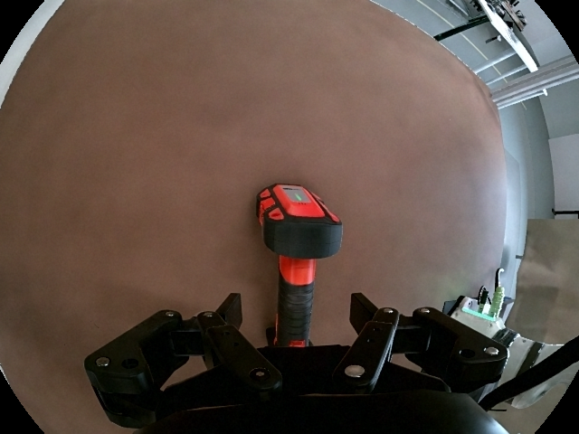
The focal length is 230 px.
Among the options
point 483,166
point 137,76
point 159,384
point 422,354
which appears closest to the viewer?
point 159,384

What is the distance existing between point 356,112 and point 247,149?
164 millimetres

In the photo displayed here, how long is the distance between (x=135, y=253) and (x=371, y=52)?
46.4cm

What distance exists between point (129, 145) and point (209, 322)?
245mm

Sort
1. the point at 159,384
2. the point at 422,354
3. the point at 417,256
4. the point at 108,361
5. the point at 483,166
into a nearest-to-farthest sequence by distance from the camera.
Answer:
the point at 108,361
the point at 159,384
the point at 422,354
the point at 417,256
the point at 483,166

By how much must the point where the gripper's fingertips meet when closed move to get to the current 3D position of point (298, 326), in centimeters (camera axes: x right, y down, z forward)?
(0.3, 4.0, 4.0)

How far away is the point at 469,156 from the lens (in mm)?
352

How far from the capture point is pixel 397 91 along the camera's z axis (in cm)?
30.6

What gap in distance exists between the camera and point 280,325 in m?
0.195

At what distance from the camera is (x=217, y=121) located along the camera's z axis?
243 millimetres

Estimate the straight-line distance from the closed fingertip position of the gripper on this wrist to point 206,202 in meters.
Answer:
0.155

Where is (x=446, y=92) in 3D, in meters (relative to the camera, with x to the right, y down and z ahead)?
(0.330, -0.262, 0.342)

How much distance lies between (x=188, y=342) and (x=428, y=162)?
0.391 m

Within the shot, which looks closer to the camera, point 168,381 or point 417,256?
point 168,381

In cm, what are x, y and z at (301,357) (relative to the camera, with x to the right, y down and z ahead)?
(0.4, 4.7, 6.6)

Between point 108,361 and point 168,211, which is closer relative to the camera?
point 108,361

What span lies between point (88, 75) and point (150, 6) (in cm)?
16.0

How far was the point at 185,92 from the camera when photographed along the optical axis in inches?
9.16

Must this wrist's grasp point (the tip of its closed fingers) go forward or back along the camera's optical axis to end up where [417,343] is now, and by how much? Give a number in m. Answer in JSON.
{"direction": "back", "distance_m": 0.065}

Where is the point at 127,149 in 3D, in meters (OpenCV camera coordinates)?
(-0.198, -0.082, 0.216)

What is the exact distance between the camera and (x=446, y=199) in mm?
329

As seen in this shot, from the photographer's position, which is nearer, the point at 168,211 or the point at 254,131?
the point at 168,211

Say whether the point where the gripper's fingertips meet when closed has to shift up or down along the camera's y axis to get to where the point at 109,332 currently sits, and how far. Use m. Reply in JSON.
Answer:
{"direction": "down", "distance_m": 0.094}

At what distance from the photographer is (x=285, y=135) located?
26.2cm

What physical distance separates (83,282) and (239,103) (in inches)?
12.24

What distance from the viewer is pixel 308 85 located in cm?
26.9

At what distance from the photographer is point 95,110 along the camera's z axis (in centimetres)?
20.1
